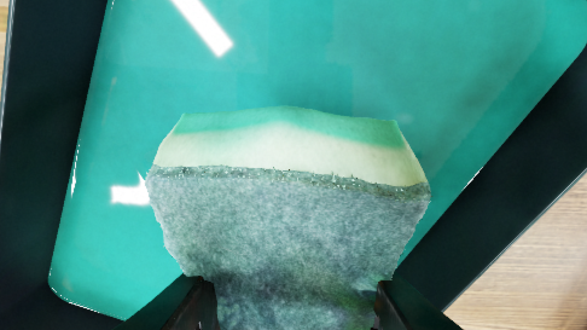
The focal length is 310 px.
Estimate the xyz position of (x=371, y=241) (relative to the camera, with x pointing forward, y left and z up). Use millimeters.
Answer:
(65, -17, -16)

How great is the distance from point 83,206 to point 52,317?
0.246 ft

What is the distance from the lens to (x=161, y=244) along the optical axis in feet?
0.532

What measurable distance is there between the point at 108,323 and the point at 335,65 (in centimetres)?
19.4

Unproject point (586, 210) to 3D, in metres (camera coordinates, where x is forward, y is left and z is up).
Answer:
(0.165, -0.155, -0.024)

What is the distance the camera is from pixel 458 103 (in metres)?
0.129

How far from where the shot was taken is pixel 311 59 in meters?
0.122

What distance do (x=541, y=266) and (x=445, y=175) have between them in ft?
0.327

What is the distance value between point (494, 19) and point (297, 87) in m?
0.078

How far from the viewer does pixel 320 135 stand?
66 mm

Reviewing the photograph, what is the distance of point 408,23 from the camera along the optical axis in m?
0.116

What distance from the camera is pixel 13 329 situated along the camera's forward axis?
157mm

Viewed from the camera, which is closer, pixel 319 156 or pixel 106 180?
pixel 319 156

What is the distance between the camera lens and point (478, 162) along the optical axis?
5.52 inches

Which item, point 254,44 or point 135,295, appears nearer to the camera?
point 254,44

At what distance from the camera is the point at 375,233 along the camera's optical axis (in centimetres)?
6.4

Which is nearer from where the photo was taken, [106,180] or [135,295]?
[106,180]
